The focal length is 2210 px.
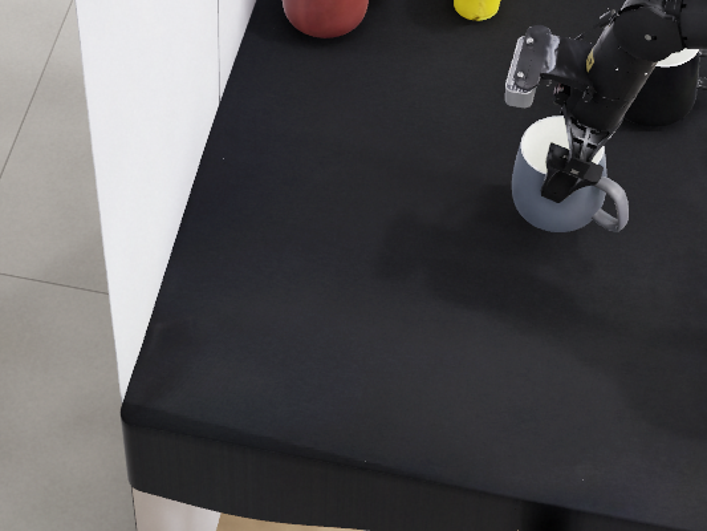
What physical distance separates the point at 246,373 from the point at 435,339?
187 millimetres

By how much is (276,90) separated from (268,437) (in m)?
0.43

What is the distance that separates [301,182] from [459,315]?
227 mm

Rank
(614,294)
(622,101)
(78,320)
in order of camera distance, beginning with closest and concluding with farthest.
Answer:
(622,101), (614,294), (78,320)

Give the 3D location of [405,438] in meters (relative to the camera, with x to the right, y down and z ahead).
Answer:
(0.048, 0.162, 2.068)

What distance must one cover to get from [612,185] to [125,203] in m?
0.48

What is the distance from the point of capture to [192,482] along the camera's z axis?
2131 mm

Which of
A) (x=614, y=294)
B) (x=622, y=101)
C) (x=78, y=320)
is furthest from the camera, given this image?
(x=78, y=320)

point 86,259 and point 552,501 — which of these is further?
point 86,259

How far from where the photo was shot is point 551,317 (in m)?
2.16

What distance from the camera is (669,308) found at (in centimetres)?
216.5

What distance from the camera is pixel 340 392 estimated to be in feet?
6.88

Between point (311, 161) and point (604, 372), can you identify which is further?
point (311, 161)

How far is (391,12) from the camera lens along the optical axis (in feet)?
7.87

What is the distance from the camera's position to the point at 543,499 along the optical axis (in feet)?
6.66

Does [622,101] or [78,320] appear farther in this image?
[78,320]

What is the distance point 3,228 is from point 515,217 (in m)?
1.14

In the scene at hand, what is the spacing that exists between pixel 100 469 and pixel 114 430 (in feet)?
0.20

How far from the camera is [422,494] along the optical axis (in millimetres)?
2060

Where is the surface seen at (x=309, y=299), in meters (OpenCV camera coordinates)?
(-0.043, 0.033, 2.164)

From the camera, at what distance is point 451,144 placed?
7.506 feet

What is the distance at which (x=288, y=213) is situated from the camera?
2.23 meters

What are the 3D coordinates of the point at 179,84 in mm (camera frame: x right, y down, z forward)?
(-163, -170, 2075)
